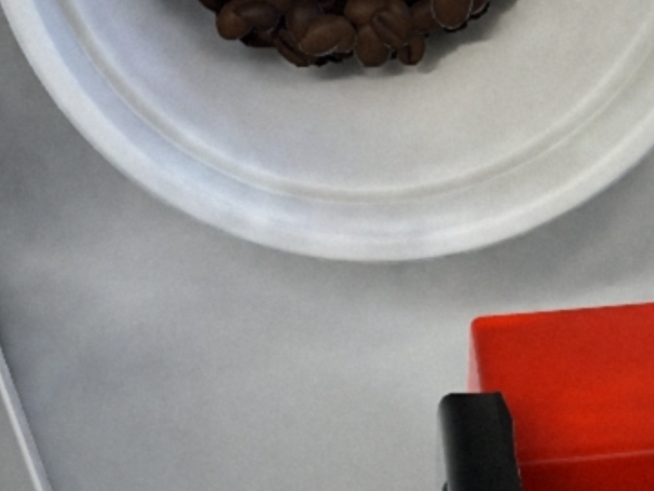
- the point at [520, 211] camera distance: 285 millimeters
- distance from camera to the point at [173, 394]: 369 millimeters
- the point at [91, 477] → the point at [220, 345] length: 54 millimeters
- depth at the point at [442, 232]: 288 millimeters
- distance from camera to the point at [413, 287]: 354 millimeters
